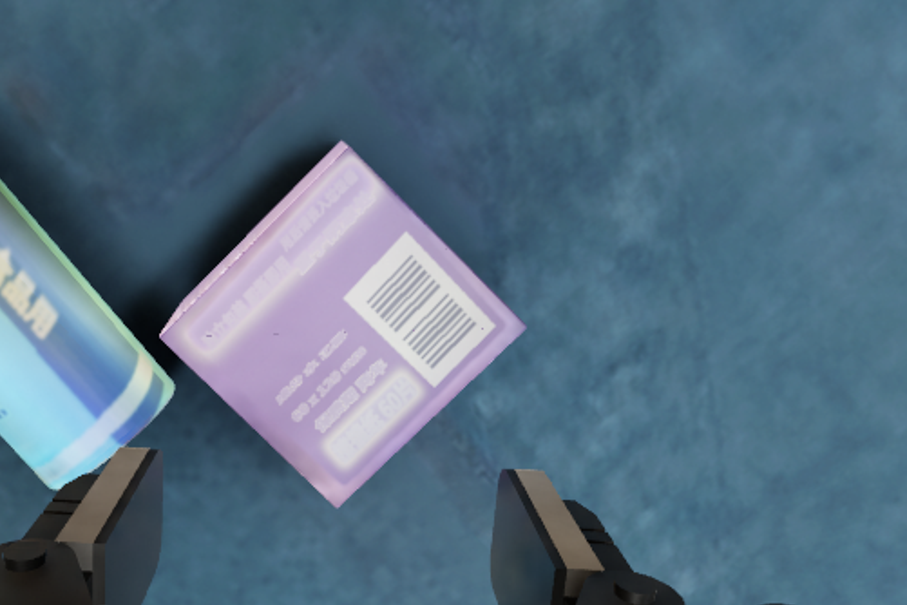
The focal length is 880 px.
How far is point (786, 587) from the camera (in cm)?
29.9
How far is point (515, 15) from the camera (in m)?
0.26
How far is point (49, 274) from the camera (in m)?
0.23
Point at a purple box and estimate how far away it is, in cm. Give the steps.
Location: (330, 330)
Edges: (246, 421), (434, 233)
Size in the image = sqrt((434 - 246)^2 + (421 - 233)^2) = 266 px
Real size ≈ 7.0 cm
Depth = focal length * real size / size in the image = 880 * 7.0 / 266 = 23.2 cm
